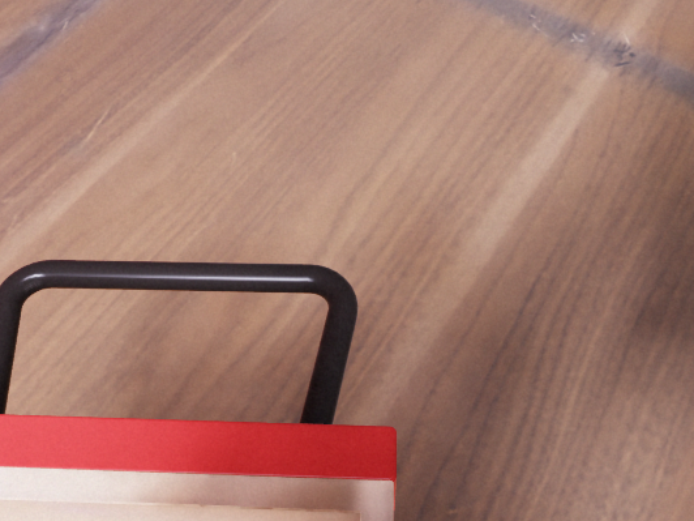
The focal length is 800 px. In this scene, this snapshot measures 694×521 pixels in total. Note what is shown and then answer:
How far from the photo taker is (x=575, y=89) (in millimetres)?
423

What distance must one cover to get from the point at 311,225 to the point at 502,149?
106 millimetres

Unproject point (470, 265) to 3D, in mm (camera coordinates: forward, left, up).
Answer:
(365, -56, -2)

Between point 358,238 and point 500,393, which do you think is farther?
point 358,238

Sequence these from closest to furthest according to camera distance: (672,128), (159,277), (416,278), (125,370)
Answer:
1. (159,277)
2. (125,370)
3. (416,278)
4. (672,128)

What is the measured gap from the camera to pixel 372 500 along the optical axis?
13.2cm

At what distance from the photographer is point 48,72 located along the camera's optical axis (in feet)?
1.359

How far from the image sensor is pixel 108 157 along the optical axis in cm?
38.7

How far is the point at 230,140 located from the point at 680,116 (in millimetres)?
231

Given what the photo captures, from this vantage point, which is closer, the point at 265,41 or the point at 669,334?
the point at 669,334

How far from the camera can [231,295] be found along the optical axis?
13.83 inches

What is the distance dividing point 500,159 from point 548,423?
13.4cm

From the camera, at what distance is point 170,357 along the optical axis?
13.20 inches

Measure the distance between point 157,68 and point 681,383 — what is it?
29.4cm

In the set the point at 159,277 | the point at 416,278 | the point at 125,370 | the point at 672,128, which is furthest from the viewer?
the point at 672,128

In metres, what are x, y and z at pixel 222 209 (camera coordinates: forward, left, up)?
(0.375, 0.058, 0.024)

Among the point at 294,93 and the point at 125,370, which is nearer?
the point at 125,370

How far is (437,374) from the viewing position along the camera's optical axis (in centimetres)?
33.7

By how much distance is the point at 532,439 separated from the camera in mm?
324

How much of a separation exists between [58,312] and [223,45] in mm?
173

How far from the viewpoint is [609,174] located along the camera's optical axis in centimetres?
39.5

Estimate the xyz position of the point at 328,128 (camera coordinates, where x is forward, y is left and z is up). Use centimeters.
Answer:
(40.2, 1.0, 6.6)

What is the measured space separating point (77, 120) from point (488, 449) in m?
0.251
